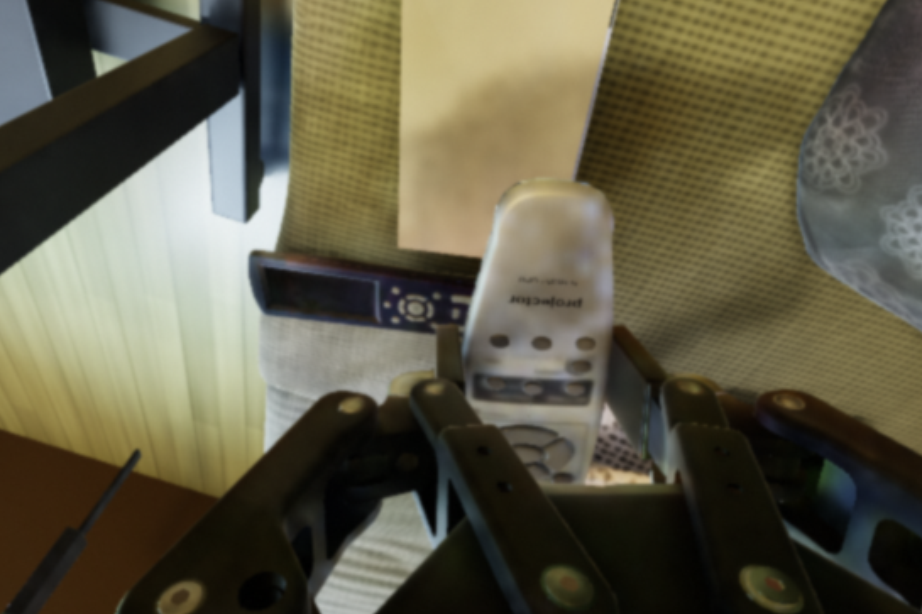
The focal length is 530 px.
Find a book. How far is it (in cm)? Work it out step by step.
Pixel: (491, 43)
Opposite edges: (401, 95), (588, 126)
Size in pixels = √((588 − 401)² + (126 − 95)²) = 190 px
Real size ≈ 10.4 cm
Depth = focal length × real size ÷ size in pixels = 530 × 10.4 ÷ 190 = 29.0 cm
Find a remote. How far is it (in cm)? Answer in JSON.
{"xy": [283, 290], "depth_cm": 41.0}
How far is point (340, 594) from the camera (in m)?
0.900
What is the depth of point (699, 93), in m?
0.315
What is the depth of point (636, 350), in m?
0.144
